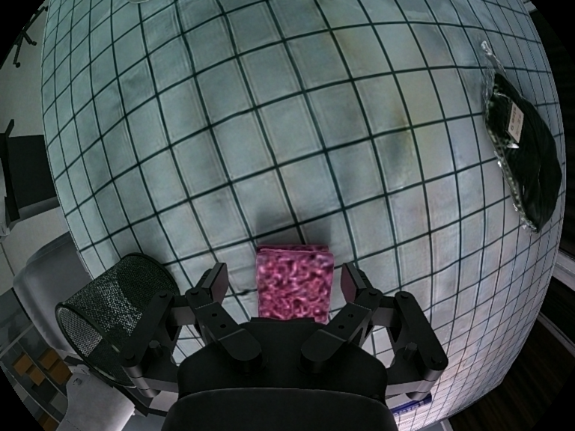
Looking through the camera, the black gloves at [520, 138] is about 12.6 centimeters away.
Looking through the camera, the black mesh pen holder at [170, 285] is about 18.5 centimeters away.
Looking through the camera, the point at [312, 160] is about 16.2 centimeters away.
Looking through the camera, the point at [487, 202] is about 16.7 centimeters away.
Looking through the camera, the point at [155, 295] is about 10.7 centimeters away.
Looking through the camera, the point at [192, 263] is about 18.9 centimeters away.
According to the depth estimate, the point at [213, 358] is 7.2 centimeters from the camera.
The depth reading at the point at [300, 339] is 8.5 centimeters.
